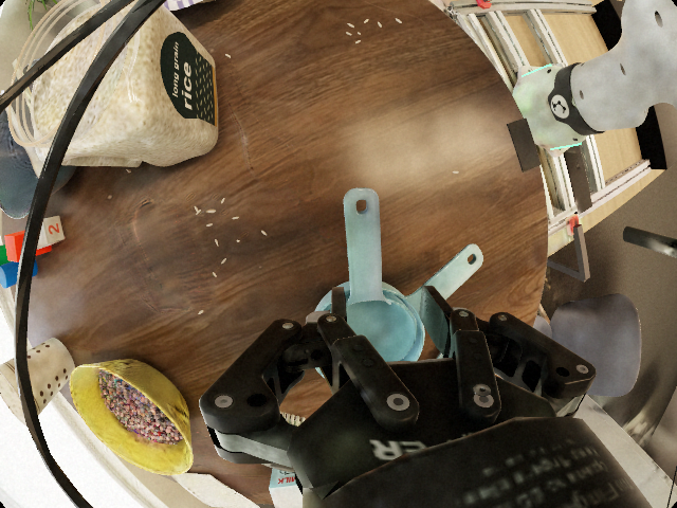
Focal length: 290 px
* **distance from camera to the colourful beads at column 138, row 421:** 262 mm
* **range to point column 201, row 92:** 175 mm
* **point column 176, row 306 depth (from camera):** 257 mm
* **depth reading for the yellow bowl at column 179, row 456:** 257 mm
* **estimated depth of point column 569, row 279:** 1465 mm
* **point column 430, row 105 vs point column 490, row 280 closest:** point column 430, row 105
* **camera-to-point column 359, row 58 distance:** 211 mm
